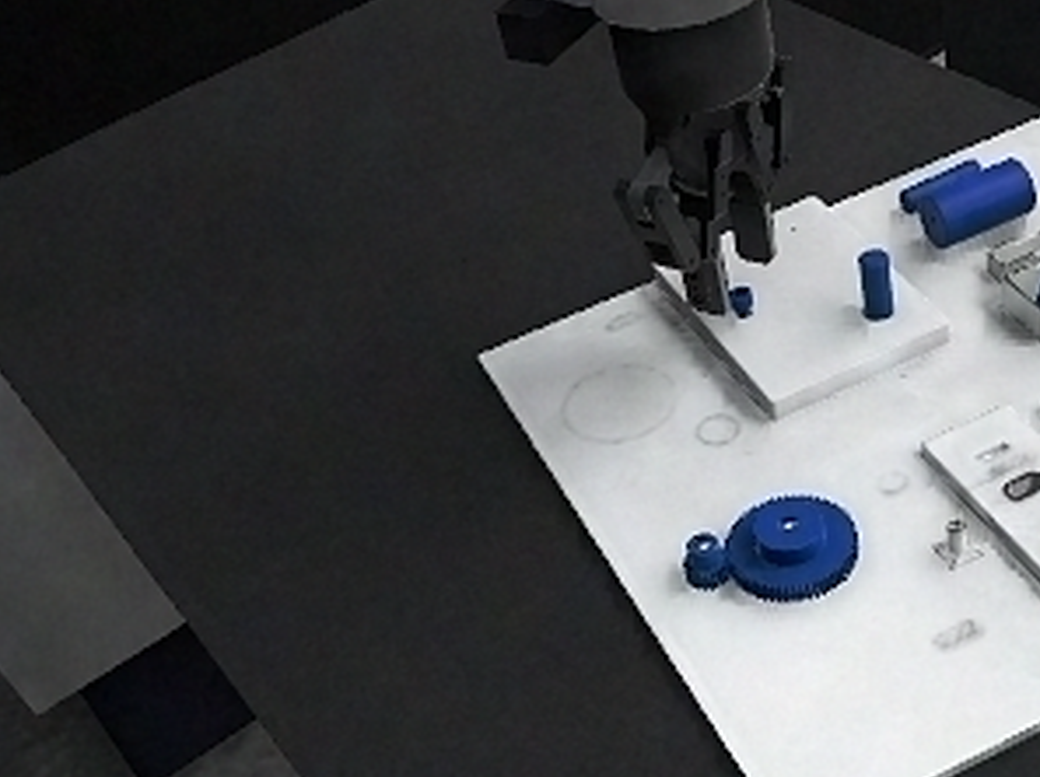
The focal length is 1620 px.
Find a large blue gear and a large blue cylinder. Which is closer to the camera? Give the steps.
Large blue gear: at (821, 523), depth ≈ 74.3 cm
Large blue cylinder: at (954, 215), depth ≈ 89.0 cm
Comparison: 74.3 < 89.0
Closer to the camera: large blue gear
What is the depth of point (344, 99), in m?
1.185
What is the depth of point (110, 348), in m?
1.002
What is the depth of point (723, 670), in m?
0.717
